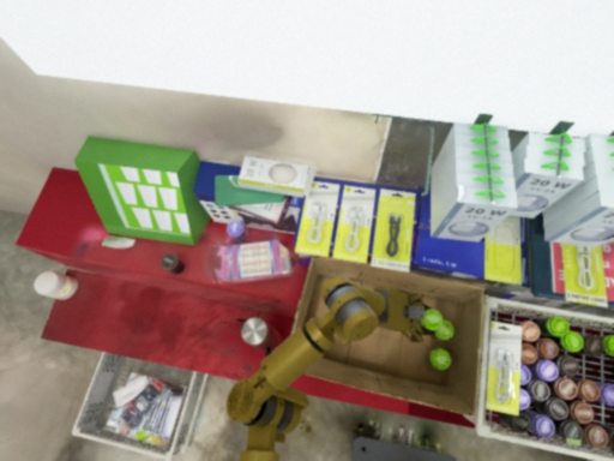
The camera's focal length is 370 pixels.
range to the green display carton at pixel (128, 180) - 102 cm.
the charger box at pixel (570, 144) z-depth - 66 cm.
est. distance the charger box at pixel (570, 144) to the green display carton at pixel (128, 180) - 103 cm.
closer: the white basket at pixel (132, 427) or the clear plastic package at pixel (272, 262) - The clear plastic package.
